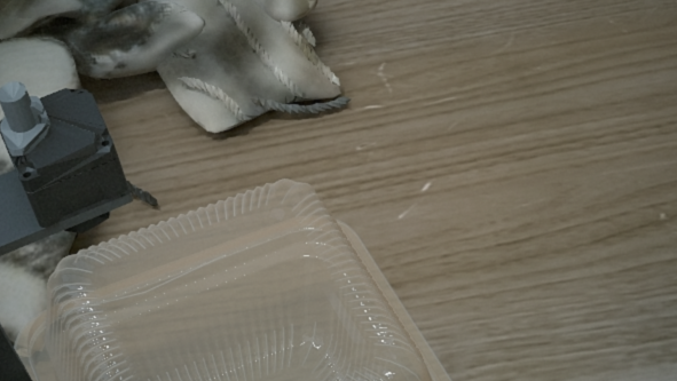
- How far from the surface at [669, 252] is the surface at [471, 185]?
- ~8.4 centimeters.
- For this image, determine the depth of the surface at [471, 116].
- ~65.3 centimeters.
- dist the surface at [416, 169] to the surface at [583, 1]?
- ~13.0 centimeters.
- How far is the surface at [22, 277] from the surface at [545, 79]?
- ~23.8 centimeters.
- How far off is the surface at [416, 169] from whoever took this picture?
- ~63.2 centimeters.
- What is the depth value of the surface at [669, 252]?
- ~59.2 centimeters.
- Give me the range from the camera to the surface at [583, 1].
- ~70.2 centimeters.
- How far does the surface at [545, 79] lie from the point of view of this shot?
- ~66.6 centimeters.
